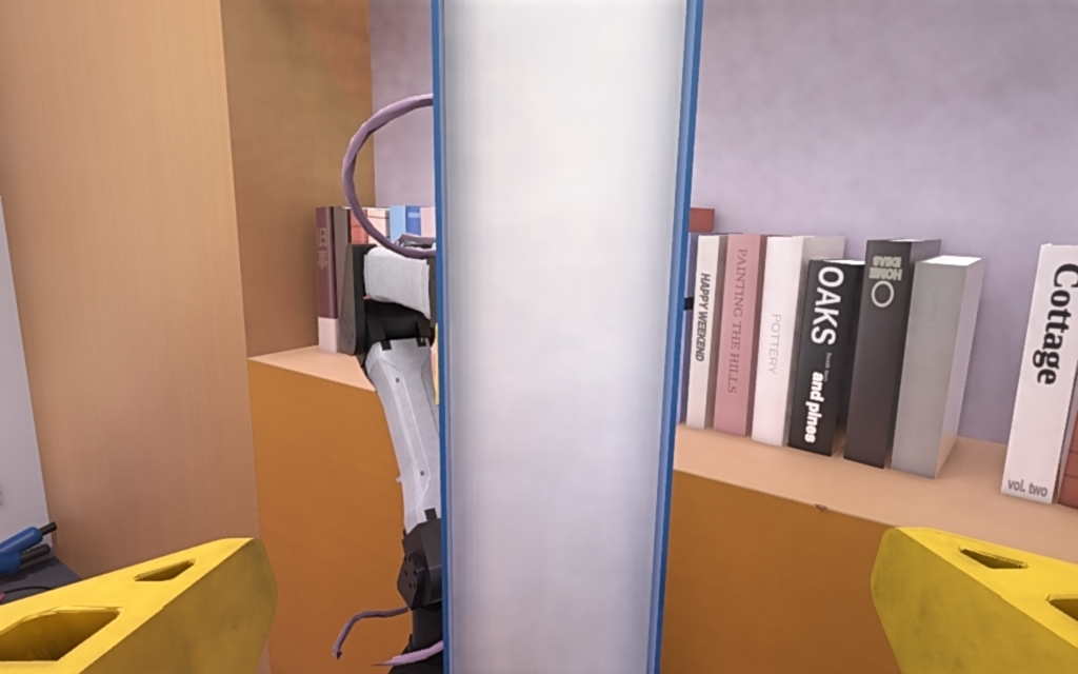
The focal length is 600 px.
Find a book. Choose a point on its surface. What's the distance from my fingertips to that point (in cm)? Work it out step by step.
Where the fingertips would meet: at (569, 560), depth ≈ 9.3 cm
Book: at (927, 401), depth ≈ 59.7 cm
Forward = object depth - fingertip depth = 59.7 - 9.3 = 50.4 cm
Right of the fingertips ≈ 38.2 cm
Down from the fingertips ≈ 3.0 cm
Total distance = √(forward² + right² + down²) = √(50.4² + 38.2² + 3.0²) = 63.3 cm
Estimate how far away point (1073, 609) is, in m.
0.068
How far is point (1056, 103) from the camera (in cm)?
63.6
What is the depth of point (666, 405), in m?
0.102
